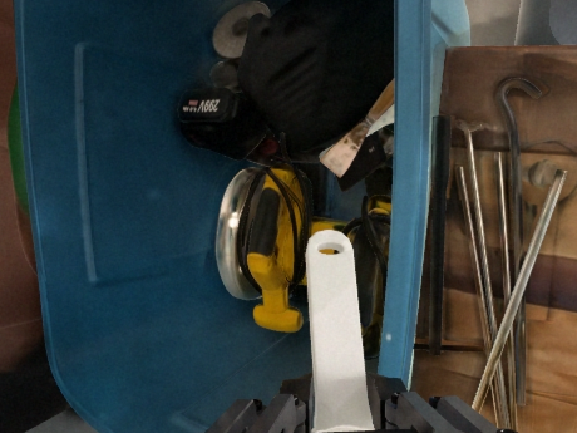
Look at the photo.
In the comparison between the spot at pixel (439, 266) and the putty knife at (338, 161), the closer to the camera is the spot at pixel (439, 266).
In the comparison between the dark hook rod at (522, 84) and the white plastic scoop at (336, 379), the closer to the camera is the white plastic scoop.
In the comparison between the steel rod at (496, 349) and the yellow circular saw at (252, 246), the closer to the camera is the steel rod.
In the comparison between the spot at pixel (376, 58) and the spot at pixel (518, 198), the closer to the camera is the spot at pixel (518, 198).
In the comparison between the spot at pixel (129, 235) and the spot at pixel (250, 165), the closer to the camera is the spot at pixel (129, 235).
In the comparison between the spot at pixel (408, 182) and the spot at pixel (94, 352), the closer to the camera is the spot at pixel (408, 182).
